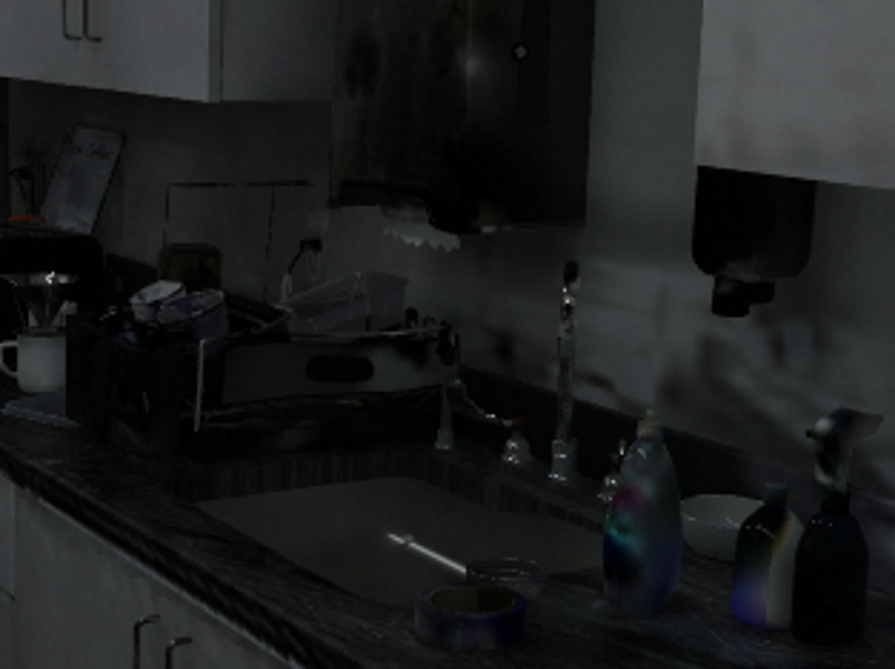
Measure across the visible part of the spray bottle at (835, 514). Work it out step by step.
Physical span ~ 22.9 cm
Edge pixels: (825, 645), (845, 406)
Span in pixels = sqrt((845 - 825)**2 + (645 - 406)**2) = 240 px
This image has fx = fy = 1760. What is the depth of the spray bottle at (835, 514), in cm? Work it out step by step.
Depth = focal length * physical span / span in pixels = 1760 * 22.9 / 240 = 167.9 cm
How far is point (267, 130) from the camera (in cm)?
295.0
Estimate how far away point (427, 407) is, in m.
2.423
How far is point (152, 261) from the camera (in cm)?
335.6
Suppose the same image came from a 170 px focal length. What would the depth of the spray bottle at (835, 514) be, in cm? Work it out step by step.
Depth = focal length * physical span / span in pixels = 170 * 22.9 / 240 = 16.2 cm
